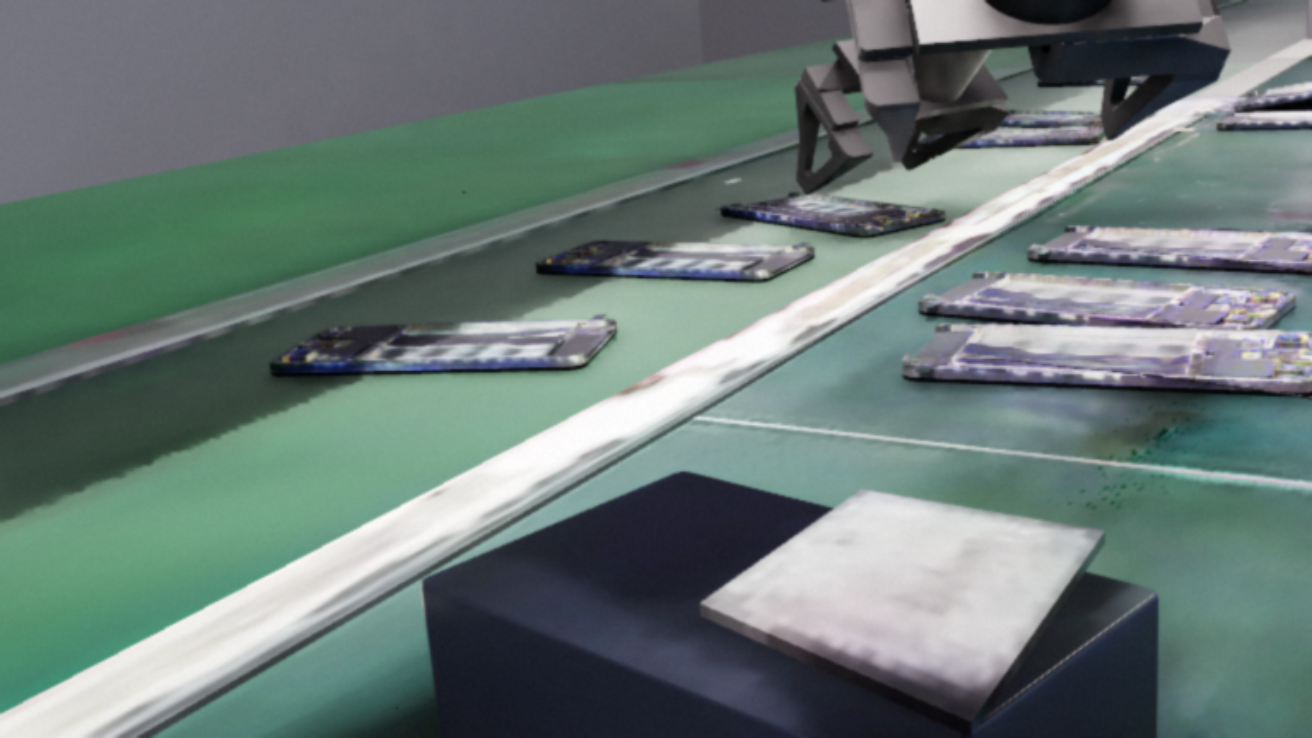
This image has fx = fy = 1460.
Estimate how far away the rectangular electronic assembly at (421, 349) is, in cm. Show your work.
True size ~ 16.7 cm
Endpoints: (278, 356), (609, 341)
Apparent size = sqrt((609 - 278)**2 + (356 - 341)**2) = 331 px
Distance from the camera = focal length * true size / apparent size = 1460 * 16.7 / 331 = 73.7 cm
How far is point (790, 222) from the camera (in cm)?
100.6
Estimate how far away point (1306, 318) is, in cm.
66.9
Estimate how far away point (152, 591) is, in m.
0.473
